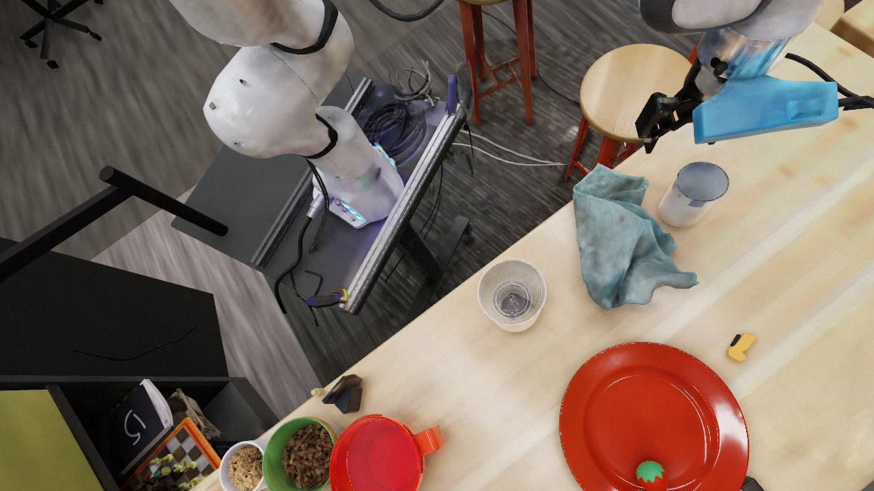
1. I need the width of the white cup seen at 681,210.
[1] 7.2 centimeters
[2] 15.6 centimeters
[1]
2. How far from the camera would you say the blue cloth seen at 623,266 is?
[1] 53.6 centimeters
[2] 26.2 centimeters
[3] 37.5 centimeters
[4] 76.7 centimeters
[1]
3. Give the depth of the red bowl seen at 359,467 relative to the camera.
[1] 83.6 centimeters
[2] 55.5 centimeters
[2]
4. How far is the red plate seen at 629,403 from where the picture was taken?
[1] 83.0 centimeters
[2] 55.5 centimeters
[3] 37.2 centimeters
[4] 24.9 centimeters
[2]
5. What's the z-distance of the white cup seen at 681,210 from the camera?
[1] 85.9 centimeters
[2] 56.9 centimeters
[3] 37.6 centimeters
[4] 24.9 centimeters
[2]
